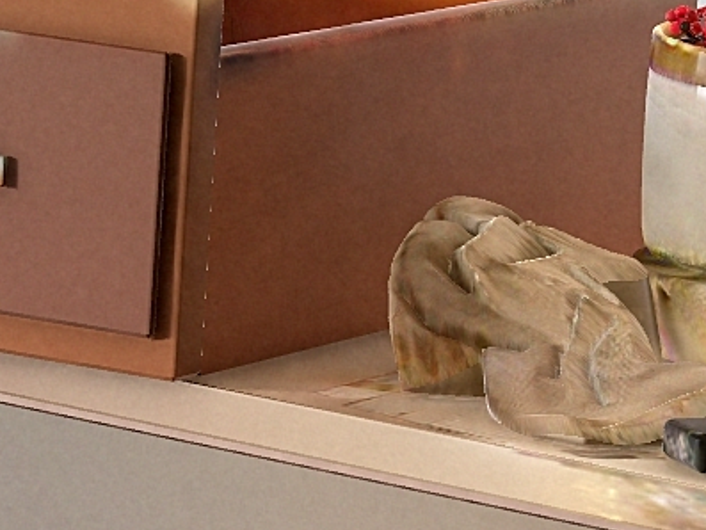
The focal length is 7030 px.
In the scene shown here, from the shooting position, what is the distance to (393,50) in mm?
2790

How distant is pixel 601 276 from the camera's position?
9.026 ft

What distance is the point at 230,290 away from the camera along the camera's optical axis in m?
2.702

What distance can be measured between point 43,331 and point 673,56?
10.86 inches

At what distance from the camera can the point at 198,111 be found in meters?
2.660

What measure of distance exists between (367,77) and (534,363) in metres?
0.167

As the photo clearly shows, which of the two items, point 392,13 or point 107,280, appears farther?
point 392,13

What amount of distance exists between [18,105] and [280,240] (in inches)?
4.72

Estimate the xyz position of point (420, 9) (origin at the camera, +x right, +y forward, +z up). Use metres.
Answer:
(0.029, 3.059, 0.111)

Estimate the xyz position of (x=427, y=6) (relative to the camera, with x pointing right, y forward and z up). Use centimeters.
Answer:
(3.2, 305.6, 11.2)

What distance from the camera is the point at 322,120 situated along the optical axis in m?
2.747

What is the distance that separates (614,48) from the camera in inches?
116.46

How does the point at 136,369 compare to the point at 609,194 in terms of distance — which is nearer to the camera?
the point at 136,369

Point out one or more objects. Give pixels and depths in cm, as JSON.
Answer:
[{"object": "beige cloth", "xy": [509, 308], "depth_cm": 269.4}]

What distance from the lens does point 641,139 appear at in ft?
9.816

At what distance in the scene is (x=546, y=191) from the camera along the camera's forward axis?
2922 millimetres

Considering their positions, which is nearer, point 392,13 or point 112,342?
point 112,342

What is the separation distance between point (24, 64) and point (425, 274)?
0.177 metres
